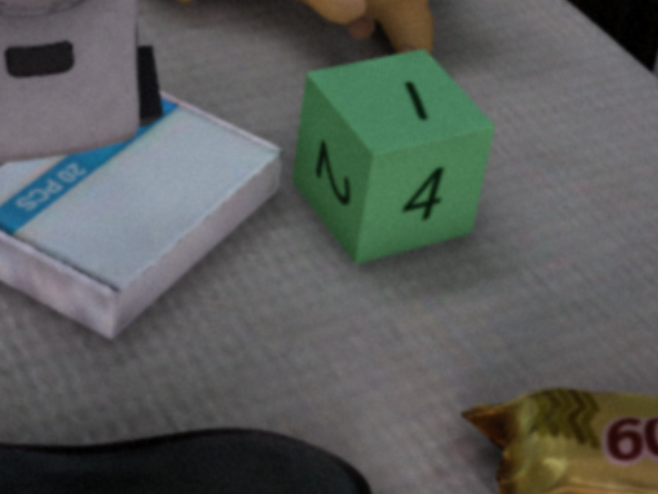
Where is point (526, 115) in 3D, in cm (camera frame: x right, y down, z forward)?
(10.6, -7.0, 89.0)

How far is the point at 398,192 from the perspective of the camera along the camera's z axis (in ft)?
2.504

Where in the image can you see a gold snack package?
[628, 485]

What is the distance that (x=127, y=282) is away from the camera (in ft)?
2.354

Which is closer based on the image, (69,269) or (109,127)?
(109,127)

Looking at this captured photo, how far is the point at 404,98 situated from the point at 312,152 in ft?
0.174

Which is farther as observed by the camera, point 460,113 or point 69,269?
point 460,113

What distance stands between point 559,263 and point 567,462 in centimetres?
16.7

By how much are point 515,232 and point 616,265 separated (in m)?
0.052

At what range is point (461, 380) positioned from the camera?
733 mm

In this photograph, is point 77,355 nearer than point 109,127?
No

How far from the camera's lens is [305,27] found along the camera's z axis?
0.929m

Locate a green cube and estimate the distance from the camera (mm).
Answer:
(373, 148), 742 mm

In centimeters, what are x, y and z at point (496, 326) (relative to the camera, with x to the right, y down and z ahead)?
(7.6, 3.6, 76.2)

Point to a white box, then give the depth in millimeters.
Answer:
(175, 190), 767 millimeters

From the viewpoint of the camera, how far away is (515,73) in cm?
92.0

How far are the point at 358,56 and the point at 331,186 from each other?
0.497 feet

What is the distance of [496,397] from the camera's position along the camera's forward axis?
2.388ft

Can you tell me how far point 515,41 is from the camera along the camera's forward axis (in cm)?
94.5

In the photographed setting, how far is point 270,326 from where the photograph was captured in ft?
2.444
